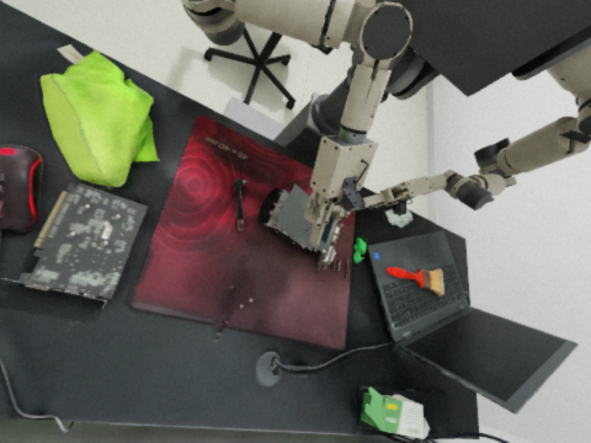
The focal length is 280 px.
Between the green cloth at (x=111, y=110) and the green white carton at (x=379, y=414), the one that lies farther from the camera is the green white carton.
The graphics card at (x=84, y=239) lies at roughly 38.3cm from the camera.
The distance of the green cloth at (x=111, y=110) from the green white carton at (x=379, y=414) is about 73.6cm.
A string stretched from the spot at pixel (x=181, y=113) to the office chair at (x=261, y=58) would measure 120.5cm.
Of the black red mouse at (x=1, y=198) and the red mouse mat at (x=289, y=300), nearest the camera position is the black red mouse.
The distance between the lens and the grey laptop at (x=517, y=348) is 66.7cm.
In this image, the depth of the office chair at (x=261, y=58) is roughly 153.9cm.
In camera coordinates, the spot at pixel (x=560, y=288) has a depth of 148.1cm.
